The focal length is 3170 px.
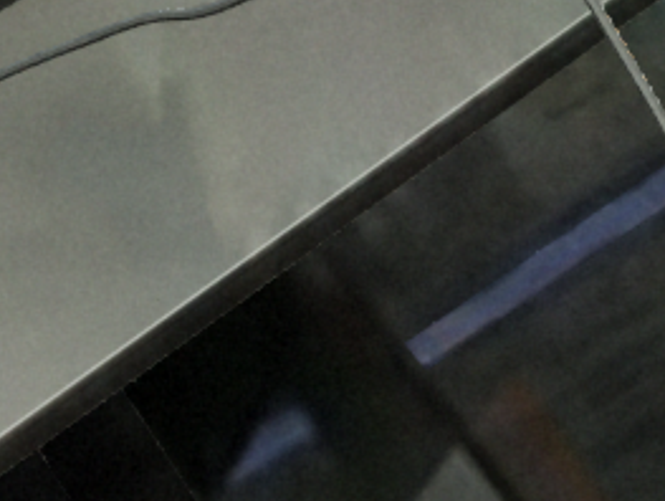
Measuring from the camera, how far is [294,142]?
1254 mm

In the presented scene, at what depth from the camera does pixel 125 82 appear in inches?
49.91

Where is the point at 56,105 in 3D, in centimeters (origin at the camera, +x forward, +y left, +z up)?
(126.4, 11.0, 5.8)

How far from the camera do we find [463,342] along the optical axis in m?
2.013

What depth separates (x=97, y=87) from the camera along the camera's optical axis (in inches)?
49.88

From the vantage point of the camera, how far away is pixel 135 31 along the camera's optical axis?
1278 millimetres

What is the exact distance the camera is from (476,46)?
50.06 inches

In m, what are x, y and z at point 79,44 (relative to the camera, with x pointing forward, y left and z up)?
(1.103, 0.088, 0.072)

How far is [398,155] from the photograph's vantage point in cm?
125.2

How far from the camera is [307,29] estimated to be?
1277mm

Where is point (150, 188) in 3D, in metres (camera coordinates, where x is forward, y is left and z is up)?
(1.247, 0.072, 0.024)

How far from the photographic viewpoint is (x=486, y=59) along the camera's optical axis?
4.163 feet
